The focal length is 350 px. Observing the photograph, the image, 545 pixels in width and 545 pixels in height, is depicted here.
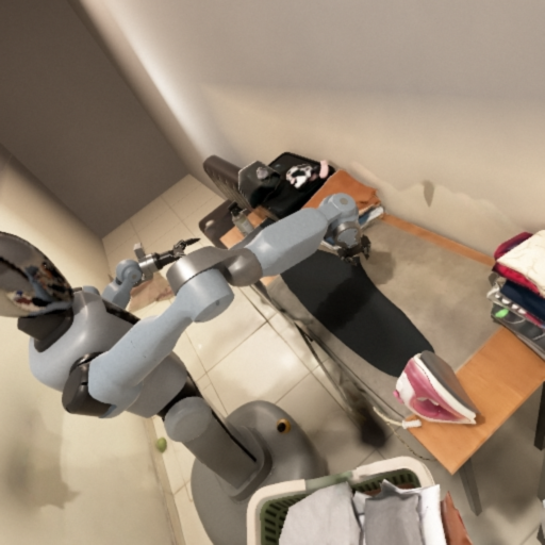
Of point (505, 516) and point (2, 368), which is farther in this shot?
point (2, 368)

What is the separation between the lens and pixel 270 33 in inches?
39.62

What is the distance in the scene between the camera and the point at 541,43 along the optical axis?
48.9 cm

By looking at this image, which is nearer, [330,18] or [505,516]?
[330,18]

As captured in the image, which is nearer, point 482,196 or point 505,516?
point 482,196

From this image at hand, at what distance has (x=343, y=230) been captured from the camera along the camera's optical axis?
2.447 feet

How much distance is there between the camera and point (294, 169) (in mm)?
1237

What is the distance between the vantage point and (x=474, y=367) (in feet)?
2.402

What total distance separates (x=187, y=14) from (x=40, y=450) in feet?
5.846

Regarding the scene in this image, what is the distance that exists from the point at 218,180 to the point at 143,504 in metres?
1.878

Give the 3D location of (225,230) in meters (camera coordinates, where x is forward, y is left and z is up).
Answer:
(2.464, 0.337, 0.299)

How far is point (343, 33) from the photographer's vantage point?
77.9cm

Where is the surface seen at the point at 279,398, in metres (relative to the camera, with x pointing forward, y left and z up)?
(1.936, -0.039, -0.706)

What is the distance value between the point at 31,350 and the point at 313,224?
726 millimetres

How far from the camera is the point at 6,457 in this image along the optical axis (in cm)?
115.8

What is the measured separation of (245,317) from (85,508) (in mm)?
1406

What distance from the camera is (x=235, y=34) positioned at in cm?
117.7

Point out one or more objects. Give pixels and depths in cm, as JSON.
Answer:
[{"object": "folded garment", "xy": [538, 333], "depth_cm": 66.6}]
